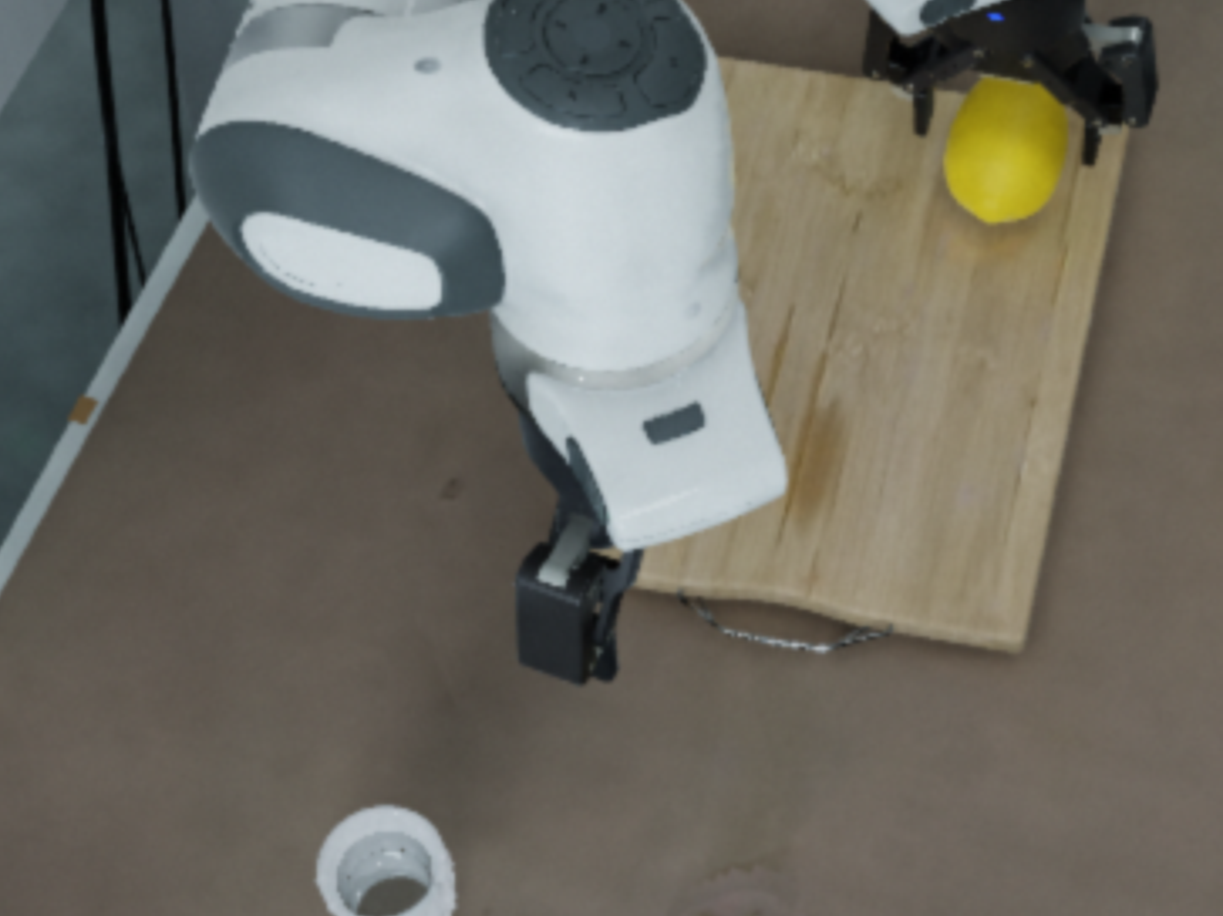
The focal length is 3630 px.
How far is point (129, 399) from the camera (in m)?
1.889
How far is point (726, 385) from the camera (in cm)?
124.8
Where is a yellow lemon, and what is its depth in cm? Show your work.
Pixel: (985, 173)
Edge pixels: (947, 140), (1063, 163)
Span in the image = sqrt((1063 - 947)**2 + (163 - 140)**2) = 118 px
True span ~ 6.2 cm
Depth = focal length * true span / span in the image = 3630 * 6.2 / 118 = 190.7 cm
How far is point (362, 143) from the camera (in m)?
1.172
